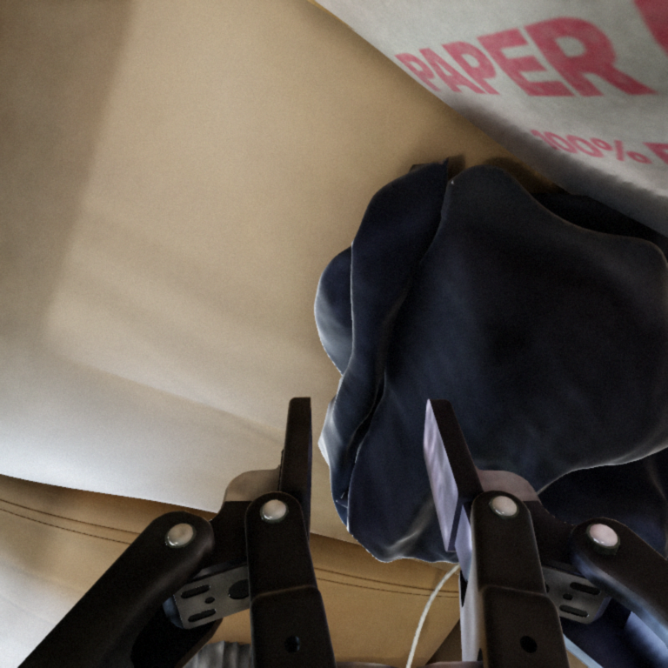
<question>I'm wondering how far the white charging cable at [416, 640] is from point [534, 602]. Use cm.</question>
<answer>37.0 cm</answer>
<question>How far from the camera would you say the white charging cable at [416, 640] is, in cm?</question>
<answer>38.5 cm</answer>
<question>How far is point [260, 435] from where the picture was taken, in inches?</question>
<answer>11.3 in</answer>
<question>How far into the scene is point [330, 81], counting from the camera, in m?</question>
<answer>0.193 m</answer>
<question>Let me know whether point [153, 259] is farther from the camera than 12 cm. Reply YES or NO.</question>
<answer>YES</answer>
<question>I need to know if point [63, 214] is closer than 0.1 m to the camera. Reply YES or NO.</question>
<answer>NO</answer>
